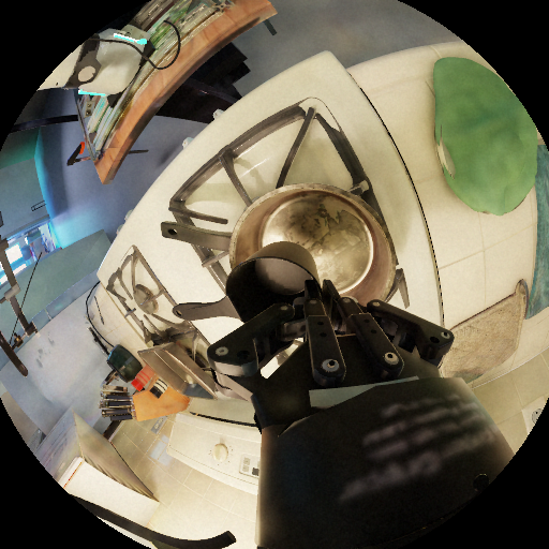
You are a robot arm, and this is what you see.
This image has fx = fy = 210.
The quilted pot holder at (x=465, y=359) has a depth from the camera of 237mm.
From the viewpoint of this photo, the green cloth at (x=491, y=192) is 110mm away.
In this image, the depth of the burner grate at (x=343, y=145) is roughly 186mm.
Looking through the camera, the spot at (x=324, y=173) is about 222mm away.
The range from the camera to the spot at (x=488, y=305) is 193mm.
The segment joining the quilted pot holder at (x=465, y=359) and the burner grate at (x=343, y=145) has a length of 403mm.
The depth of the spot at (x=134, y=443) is 616mm.
